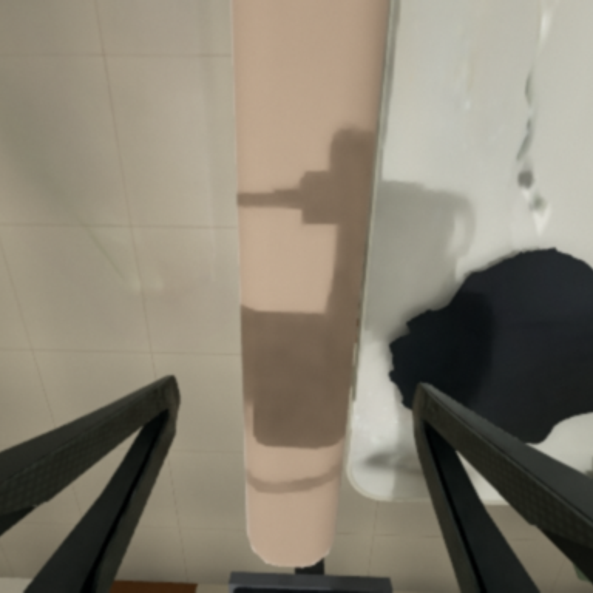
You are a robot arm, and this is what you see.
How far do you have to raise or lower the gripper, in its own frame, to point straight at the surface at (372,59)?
Nudge it 11.5 centimetres up.
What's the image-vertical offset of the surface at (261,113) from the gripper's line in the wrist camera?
Around 9.8 centimetres up, I think.
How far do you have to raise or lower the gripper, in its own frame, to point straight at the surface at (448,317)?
It's 5.5 centimetres down in the gripper's frame.
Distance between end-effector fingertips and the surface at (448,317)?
I estimate 23.9 centimetres.
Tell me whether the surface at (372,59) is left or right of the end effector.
The surface at (372,59)? right.
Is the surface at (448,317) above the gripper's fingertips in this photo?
Yes.
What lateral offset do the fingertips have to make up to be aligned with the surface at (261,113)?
Best guess: 1.2 centimetres to the left.
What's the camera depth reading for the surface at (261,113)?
Maybe 8.8 centimetres.
